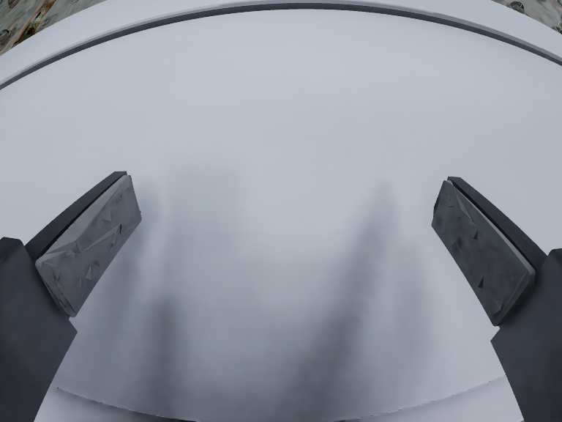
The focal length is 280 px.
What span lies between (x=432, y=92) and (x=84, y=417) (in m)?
0.249

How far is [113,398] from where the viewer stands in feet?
0.295

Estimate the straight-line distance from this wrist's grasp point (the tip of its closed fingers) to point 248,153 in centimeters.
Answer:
4.3

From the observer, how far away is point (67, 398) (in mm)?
96

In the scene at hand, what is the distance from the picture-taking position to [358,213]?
102 mm

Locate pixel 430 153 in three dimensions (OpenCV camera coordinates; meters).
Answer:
(0.064, -0.025, 0.106)

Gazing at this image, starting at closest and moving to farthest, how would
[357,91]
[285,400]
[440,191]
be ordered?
[440,191]
[285,400]
[357,91]

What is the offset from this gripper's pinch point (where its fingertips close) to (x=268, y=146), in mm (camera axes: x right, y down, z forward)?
(-6, -22, 36)

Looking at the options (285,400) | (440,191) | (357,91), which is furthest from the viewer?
(357,91)

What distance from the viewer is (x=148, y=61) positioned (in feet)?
0.383

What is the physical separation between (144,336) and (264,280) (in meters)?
0.056

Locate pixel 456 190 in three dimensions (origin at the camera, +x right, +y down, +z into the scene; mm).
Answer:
(45, -5, 61)

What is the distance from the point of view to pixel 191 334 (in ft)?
0.313

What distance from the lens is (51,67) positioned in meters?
0.121

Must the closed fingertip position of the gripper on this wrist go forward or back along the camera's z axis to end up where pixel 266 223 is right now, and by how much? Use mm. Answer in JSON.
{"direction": "forward", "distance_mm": 31}

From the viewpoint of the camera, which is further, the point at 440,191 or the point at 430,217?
the point at 430,217

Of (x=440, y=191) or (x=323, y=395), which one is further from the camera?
(x=323, y=395)

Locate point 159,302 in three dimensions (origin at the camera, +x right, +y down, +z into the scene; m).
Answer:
(-0.048, 0.036, 0.097)

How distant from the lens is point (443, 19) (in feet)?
0.390

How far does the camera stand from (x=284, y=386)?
0.301 feet

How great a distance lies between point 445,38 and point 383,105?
2.85 inches

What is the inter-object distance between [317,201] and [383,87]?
0.062m

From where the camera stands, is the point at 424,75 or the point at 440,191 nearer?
the point at 440,191

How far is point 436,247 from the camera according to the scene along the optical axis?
0.325ft

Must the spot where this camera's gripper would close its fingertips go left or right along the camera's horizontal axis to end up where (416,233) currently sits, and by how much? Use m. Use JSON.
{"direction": "right", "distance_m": 0.052}

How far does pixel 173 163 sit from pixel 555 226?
7.78 inches

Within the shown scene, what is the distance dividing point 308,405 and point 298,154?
0.100m
